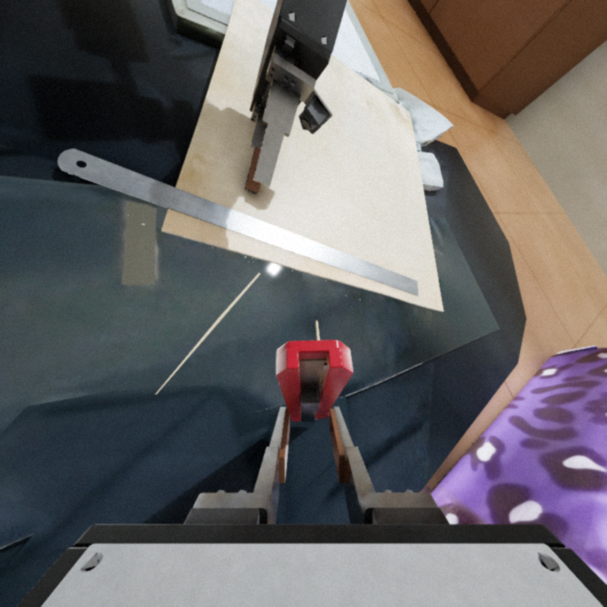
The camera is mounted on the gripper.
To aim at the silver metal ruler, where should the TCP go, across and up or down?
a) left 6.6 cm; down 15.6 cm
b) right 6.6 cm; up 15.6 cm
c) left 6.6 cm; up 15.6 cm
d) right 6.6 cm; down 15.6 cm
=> c)
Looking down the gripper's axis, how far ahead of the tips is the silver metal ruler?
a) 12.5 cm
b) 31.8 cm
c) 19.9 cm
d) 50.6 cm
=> a)
